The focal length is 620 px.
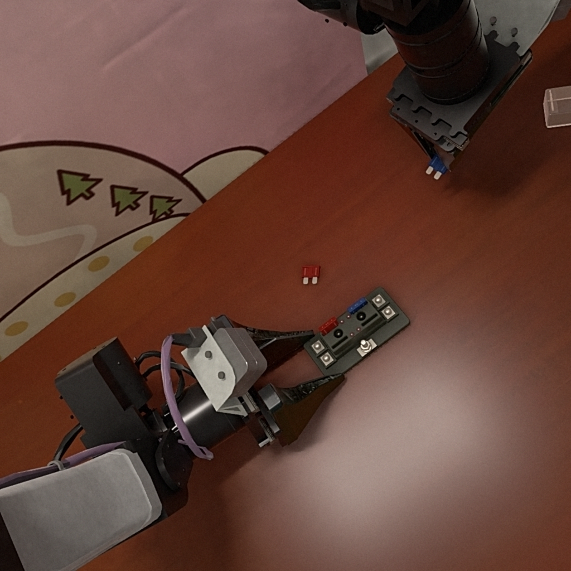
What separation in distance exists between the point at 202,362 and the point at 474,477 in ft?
0.843

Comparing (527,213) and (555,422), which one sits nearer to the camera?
(555,422)

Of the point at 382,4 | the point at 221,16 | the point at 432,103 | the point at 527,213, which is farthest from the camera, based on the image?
the point at 527,213

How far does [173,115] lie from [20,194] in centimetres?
15.4

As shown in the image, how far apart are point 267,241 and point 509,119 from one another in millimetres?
283

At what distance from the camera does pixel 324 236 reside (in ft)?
2.169

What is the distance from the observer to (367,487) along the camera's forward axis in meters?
0.558

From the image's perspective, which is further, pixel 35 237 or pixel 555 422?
pixel 35 237

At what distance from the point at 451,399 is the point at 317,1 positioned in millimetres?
353

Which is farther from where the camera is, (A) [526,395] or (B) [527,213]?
(B) [527,213]

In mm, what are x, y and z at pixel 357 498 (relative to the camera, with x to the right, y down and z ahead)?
(64, 190, 557)

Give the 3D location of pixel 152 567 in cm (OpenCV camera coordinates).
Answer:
(-12.5, 26.6, 58.8)

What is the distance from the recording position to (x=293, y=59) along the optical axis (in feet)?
2.048

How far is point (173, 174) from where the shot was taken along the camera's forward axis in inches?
25.42

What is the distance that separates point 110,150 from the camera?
568 mm

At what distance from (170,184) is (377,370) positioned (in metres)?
0.287

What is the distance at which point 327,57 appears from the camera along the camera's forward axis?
0.655 metres

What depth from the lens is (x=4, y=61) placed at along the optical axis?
446 mm

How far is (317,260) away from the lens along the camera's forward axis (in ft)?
2.144

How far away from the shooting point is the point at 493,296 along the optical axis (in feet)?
1.926

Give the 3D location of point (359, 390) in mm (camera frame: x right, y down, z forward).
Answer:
(70, 99, 592)

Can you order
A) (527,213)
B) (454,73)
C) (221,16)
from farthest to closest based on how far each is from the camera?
(527,213) → (221,16) → (454,73)

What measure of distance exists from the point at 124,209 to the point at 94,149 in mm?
97
